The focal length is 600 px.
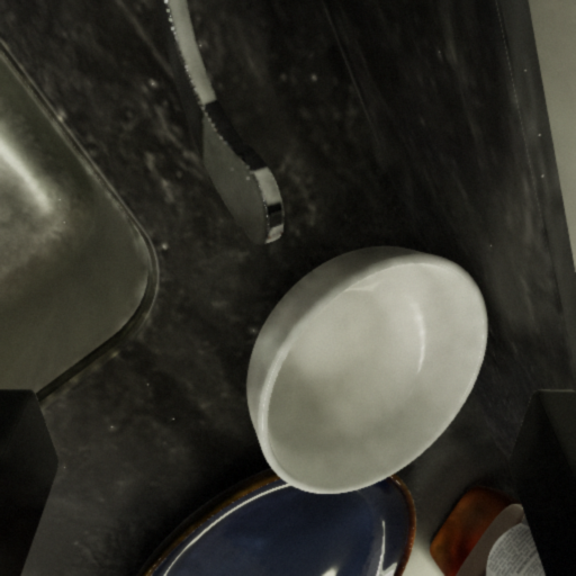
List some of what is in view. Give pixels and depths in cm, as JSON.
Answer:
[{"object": "white bowl", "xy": [334, 357], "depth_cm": 34.0}]

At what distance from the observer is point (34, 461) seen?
101 mm

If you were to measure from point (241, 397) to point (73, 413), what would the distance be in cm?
8.9

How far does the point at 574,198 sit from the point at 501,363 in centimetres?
15.7

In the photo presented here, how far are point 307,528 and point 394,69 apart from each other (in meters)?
0.29

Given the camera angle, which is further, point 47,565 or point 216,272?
point 47,565

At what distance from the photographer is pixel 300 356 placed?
32.7 centimetres

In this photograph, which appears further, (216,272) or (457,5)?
(216,272)

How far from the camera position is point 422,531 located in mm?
483

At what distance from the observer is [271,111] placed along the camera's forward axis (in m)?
0.27

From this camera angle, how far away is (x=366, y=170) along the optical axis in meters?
0.30

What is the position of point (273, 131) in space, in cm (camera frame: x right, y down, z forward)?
(-0.6, -7.1, 27.1)

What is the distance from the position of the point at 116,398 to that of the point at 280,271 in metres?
0.10

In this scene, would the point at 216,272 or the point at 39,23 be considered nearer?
the point at 39,23

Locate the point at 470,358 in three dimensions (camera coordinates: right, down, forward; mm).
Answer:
(102, 39, 332)

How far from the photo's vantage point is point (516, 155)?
0.21 meters

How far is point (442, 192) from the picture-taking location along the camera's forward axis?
277mm

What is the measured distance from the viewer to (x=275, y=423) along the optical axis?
0.32 metres
